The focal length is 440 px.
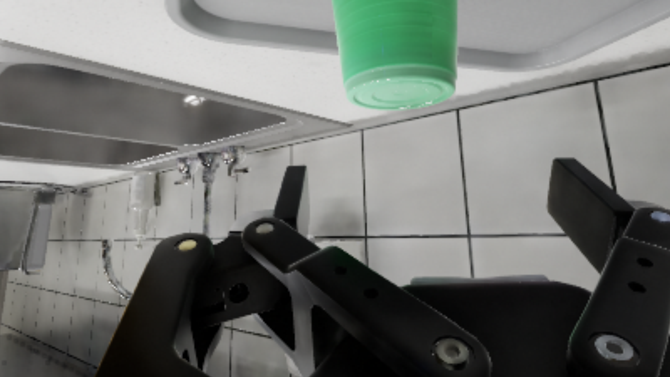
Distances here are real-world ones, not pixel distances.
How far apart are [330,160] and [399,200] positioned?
0.185 metres

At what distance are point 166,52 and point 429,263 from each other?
508mm

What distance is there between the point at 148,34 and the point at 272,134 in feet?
1.499

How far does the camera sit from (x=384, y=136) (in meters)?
0.809

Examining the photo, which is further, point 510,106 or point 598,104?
point 510,106

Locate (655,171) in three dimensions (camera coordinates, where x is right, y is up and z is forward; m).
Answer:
(0.387, 0.025, 0.534)

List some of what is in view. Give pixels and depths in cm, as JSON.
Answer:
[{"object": "soap bottle", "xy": [139, 205], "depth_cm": 131.8}]

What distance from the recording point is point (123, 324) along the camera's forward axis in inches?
3.49

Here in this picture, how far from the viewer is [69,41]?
1.398 feet

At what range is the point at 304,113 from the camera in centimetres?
72.1

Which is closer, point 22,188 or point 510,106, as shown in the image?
point 510,106

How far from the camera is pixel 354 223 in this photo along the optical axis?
850 millimetres

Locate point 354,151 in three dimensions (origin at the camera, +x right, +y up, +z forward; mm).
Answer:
(37, 79, 857)

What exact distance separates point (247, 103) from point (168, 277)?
1.874ft

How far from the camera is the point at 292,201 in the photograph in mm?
132

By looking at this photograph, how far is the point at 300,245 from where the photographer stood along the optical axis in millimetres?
108

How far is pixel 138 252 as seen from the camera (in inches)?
56.48

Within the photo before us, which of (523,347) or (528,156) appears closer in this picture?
(523,347)
